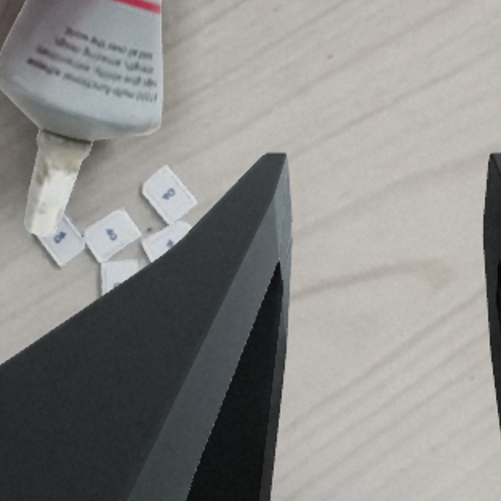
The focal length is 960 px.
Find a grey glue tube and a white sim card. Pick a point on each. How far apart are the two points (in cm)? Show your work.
Grey glue tube: at (88, 76), depth ~ 19.6 cm
White sim card: at (176, 205), depth ~ 23.4 cm
Difference across the image ~ 3.1 cm
Depth difference = 23.4 - 19.6 = 3.8 cm
Distance = sqrt(difference across the image**2 + depth difference**2) = sqrt(3.1**2 + 3.8**2) = 4.9 cm
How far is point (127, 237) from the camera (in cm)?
23.5
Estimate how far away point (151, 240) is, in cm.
23.5
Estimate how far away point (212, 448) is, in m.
0.107
